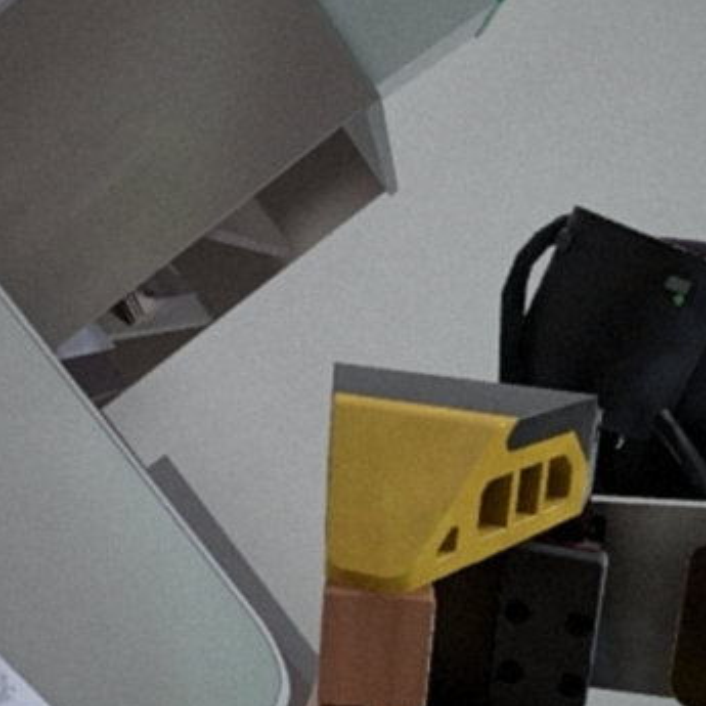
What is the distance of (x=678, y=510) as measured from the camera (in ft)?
0.735

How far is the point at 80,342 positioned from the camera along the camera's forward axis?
1132 millimetres

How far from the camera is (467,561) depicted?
0.529 feet

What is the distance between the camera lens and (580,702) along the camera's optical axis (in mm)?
217

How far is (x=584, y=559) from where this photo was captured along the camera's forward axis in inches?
8.41

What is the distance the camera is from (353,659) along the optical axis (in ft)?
0.487

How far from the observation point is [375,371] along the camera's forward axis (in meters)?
0.202

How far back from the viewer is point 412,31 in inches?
38.76

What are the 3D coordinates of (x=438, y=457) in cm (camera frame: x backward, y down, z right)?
(-16.1, 1.9, 1.5)

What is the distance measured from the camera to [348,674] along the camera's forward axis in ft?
0.488
